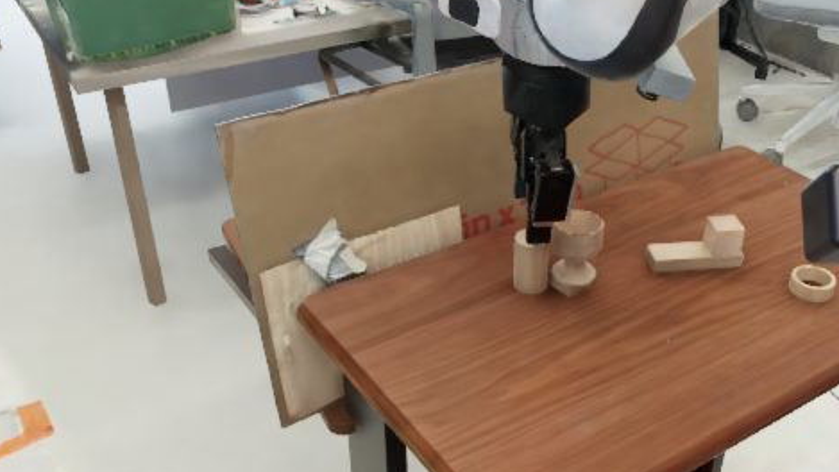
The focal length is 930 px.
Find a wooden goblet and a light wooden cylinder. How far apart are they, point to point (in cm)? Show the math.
Wooden goblet: pixel (576, 244), depth ~ 82.6 cm
Light wooden cylinder: pixel (535, 279), depth ~ 85.7 cm
Difference across the image ~ 4.8 cm
Depth difference = 85.7 - 82.6 = 3.1 cm
Distance = sqrt(difference across the image**2 + depth difference**2) = sqrt(4.8**2 + 3.1**2) = 5.7 cm
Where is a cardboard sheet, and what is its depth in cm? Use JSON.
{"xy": [396, 161], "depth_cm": 89.4}
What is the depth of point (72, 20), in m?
1.678
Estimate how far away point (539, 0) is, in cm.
53.8
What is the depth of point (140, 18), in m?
1.713
